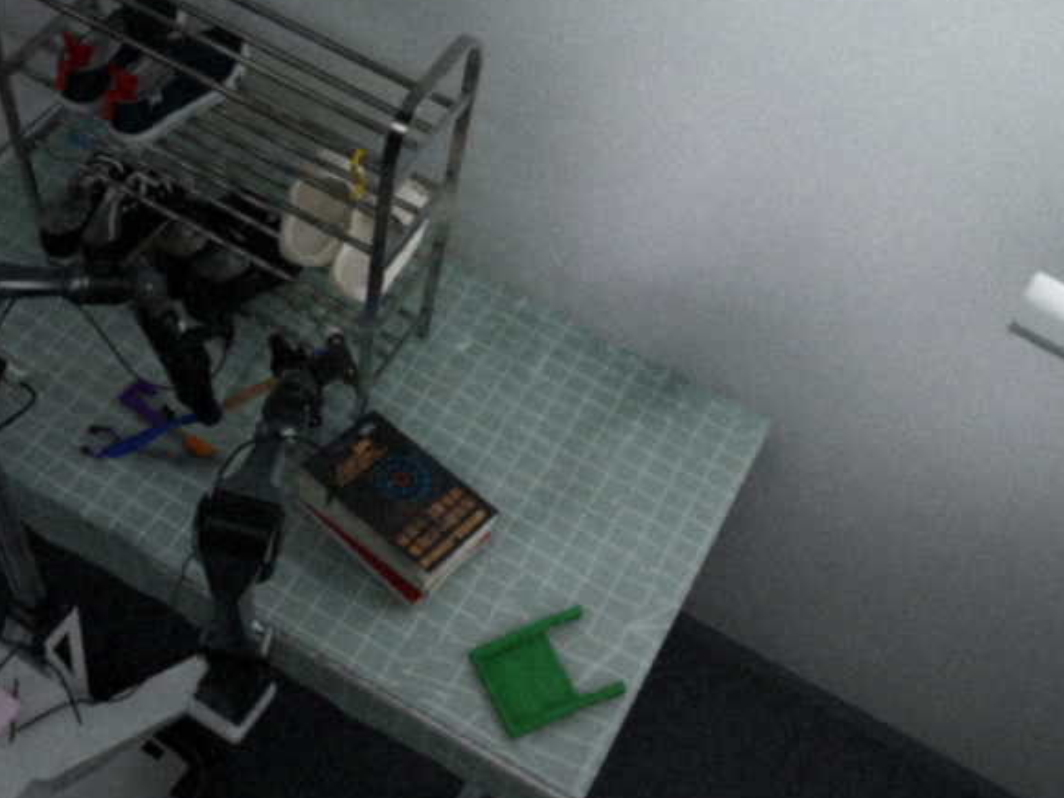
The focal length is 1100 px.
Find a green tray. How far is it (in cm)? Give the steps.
Pixel: (511, 675)
Endpoints: (527, 625), (566, 715)
Span in pixels = sqrt((566 - 527)^2 + (715 - 625)^2) = 98 px
True span: about 14.6 cm
Distance from the camera = focal length * true span / span in pixels = 1100 * 14.6 / 98 = 163.9 cm
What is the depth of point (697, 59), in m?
1.468
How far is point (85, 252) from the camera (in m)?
1.762
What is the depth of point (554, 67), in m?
1.590
